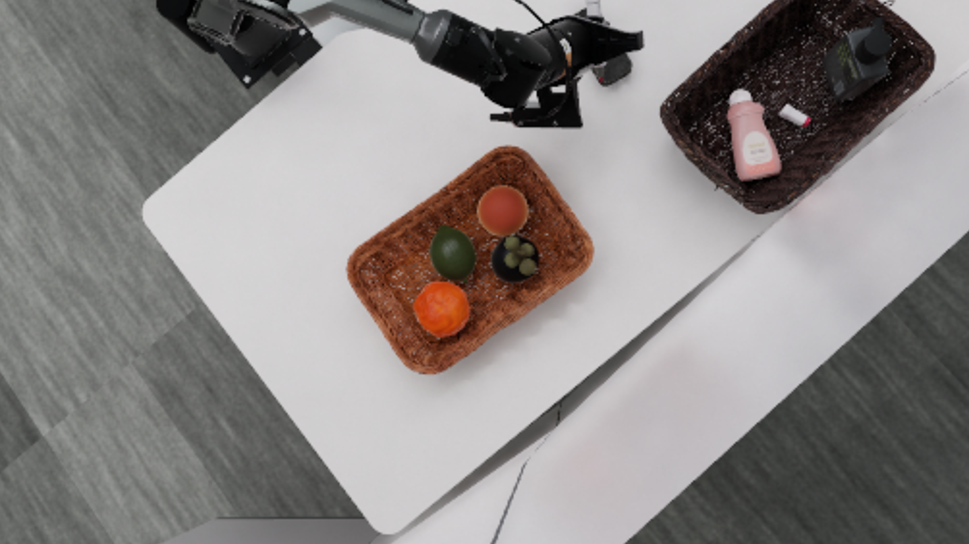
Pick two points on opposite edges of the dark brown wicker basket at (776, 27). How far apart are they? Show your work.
Physical size: about 19.9 cm
Edge pixels: (744, 27), (851, 148)
Apparent size = sqrt((851 - 744)^2 + (148 - 27)^2) = 162 px
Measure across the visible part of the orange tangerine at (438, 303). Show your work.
Physical size: about 7.3 cm
Edge pixels: (422, 288), (462, 327)
Apparent size = sqrt((462 - 422)^2 + (327 - 288)^2) = 56 px
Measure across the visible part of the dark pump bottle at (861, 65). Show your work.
Physical size: about 7.2 cm
Edge pixels: (845, 34), (872, 85)
Apparent size = sqrt((872 - 845)^2 + (85 - 34)^2) = 58 px
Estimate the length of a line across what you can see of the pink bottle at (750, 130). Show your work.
Physical size: about 10.1 cm
Edge pixels: (745, 102), (760, 177)
Apparent size = sqrt((760 - 745)^2 + (177 - 102)^2) = 76 px
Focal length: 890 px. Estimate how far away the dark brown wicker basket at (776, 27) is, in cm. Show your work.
Depth = focal length * physical size / apparent size = 890 * 19.9 / 162 = 109.3 cm
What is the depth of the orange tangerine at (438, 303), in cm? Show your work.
Depth = focal length * physical size / apparent size = 890 * 7.3 / 56 = 116.0 cm
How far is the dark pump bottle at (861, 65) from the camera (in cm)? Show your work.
Depth = focal length * physical size / apparent size = 890 * 7.2 / 58 = 110.5 cm
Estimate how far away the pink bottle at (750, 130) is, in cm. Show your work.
Depth = focal length * physical size / apparent size = 890 * 10.1 / 76 = 118.3 cm
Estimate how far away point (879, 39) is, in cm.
105.2
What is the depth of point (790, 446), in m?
1.843
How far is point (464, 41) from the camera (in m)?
0.883
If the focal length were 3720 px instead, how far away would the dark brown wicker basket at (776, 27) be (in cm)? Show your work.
Depth = focal length * physical size / apparent size = 3720 * 19.9 / 162 = 457.0 cm
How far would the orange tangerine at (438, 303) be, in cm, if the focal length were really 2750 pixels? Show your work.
Depth = focal length * physical size / apparent size = 2750 * 7.3 / 56 = 358.5 cm
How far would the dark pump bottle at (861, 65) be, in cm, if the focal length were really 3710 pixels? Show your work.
Depth = focal length * physical size / apparent size = 3710 * 7.2 / 58 = 460.6 cm
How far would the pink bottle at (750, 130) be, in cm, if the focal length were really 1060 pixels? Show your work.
Depth = focal length * physical size / apparent size = 1060 * 10.1 / 76 = 140.9 cm
